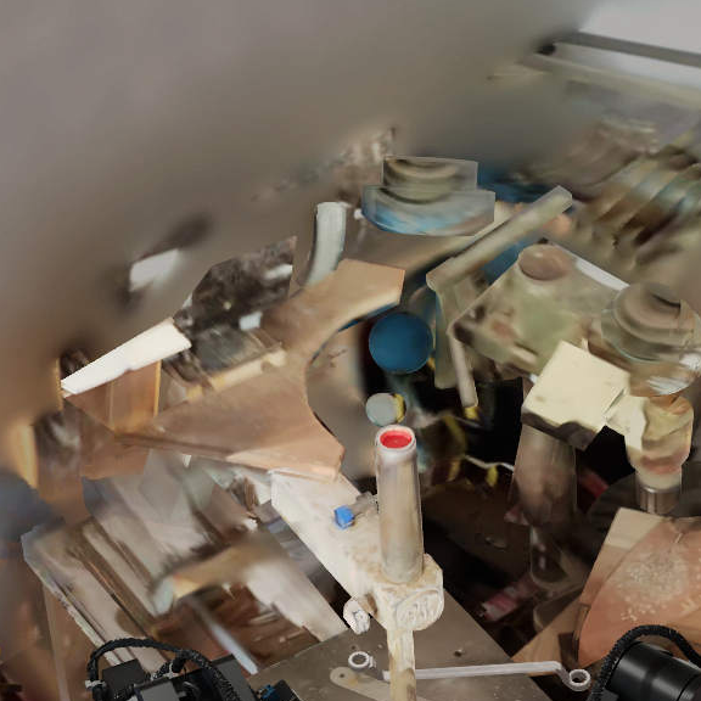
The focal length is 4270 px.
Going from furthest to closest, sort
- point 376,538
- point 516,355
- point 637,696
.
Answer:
point 516,355, point 376,538, point 637,696

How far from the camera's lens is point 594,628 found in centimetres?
446.3

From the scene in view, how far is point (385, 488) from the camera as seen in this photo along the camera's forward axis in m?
3.962

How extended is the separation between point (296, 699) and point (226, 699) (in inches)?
12.79

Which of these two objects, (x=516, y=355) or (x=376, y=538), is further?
(x=516, y=355)

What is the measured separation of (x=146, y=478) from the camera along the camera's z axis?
14.977 ft

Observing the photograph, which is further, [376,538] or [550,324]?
[550,324]

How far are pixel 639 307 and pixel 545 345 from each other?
13.5 cm

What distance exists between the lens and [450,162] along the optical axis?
4.431 m

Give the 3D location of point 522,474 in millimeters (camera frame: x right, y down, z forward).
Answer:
(185, 133, 4583)

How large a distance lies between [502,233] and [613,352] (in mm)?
236

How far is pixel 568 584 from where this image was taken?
15.565 ft

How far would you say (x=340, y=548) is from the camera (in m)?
4.088

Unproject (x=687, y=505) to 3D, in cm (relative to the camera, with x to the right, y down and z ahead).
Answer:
(38.0, 17.5, 482.5)

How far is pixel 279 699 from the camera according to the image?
402.2cm

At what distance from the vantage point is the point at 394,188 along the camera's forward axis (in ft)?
14.530

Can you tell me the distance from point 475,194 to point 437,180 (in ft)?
0.136

